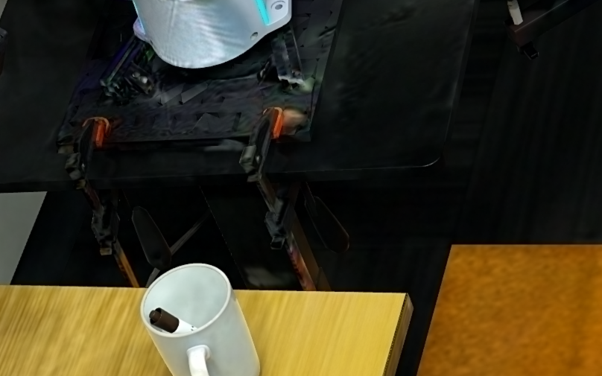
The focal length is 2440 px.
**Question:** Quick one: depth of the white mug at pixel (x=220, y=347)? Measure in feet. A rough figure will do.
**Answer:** 8 feet

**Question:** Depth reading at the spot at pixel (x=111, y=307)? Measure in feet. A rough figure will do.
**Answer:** 8 feet

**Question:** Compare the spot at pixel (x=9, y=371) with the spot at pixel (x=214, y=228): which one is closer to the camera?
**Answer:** the spot at pixel (x=9, y=371)

